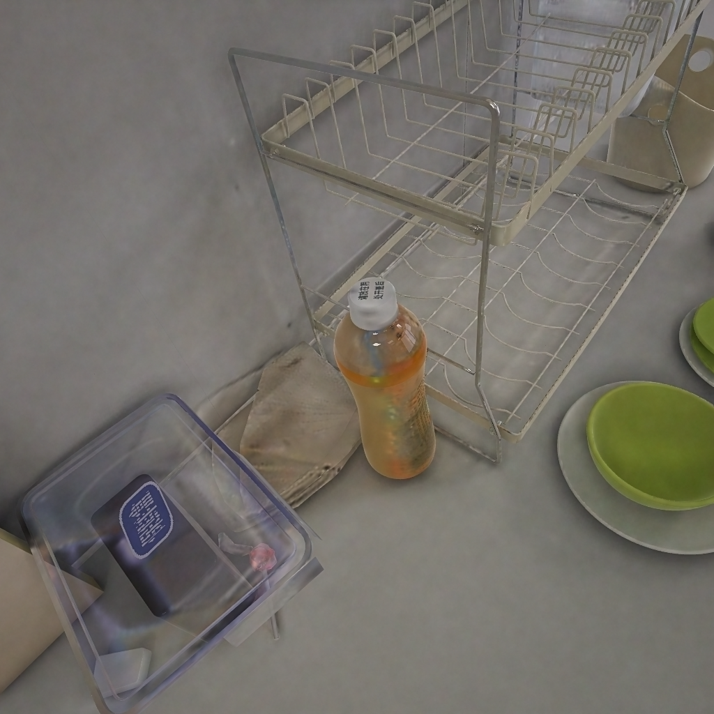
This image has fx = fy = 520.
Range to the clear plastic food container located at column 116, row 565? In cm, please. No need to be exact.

35 cm

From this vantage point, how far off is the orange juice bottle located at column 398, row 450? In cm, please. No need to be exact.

43 cm

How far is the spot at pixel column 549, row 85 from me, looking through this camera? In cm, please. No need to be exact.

60 cm

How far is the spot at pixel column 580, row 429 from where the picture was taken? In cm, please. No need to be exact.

47 cm

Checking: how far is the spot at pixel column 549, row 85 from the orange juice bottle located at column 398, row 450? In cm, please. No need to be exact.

47 cm

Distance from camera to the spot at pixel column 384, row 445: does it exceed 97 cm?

no

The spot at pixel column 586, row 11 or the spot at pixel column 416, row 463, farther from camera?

the spot at pixel column 586, row 11

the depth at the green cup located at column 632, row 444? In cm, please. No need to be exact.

45 cm

